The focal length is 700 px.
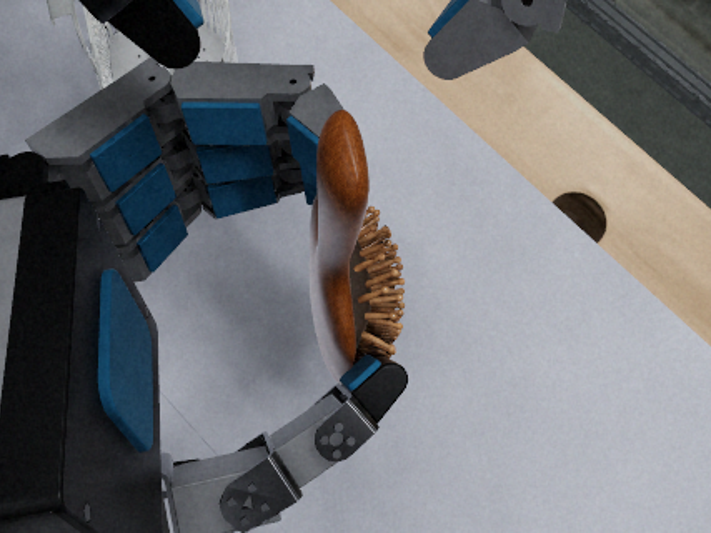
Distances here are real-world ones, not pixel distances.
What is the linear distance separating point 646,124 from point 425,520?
99.0cm

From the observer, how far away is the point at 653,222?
0.550 metres

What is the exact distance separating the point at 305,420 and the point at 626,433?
0.275 meters

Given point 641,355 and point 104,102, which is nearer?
point 104,102

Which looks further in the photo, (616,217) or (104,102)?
(616,217)

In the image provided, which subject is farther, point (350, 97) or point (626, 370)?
point (350, 97)

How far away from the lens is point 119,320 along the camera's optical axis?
0.810ft

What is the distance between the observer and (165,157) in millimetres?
310

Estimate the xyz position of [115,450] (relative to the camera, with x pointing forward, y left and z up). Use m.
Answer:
(0.229, 0.079, -0.061)

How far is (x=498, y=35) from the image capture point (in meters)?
0.200

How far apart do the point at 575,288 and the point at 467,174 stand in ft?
0.379

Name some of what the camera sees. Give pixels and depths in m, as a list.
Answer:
- brown wooden hairbrush (337, 267): 0.273 m

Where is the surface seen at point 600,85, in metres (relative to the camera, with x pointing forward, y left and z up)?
(1.249, -0.432, 0.319)

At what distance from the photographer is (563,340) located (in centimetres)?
50.0

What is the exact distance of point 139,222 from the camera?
301mm

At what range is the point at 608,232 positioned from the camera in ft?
1.789

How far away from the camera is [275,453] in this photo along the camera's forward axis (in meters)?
0.292

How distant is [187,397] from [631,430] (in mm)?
305
